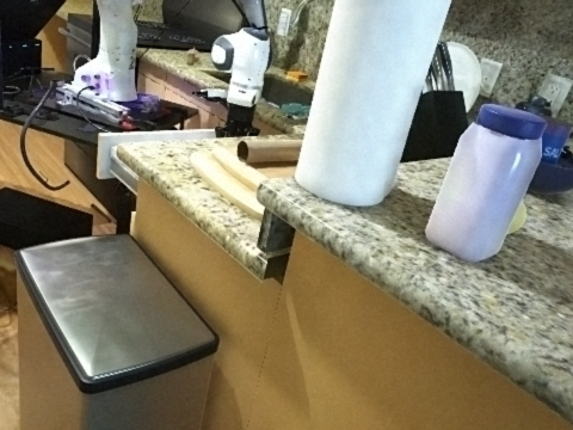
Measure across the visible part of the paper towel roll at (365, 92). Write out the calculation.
Physical span ~ 13.7 cm
Endpoints: (317, 77), (415, 108)
Span in the image = sqrt((415 - 317)**2 + (108 - 77)**2) = 103 px
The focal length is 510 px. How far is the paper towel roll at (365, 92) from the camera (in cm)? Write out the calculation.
Distance from the camera = focal length * physical span / span in the image = 510 * 13.7 / 103 = 67.8 cm
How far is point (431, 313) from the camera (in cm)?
53.4
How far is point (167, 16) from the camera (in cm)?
294.5
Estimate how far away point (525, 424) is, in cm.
51.0
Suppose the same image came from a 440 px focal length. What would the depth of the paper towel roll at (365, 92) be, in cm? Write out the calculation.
Distance from the camera = focal length * physical span / span in the image = 440 * 13.7 / 103 = 58.5 cm
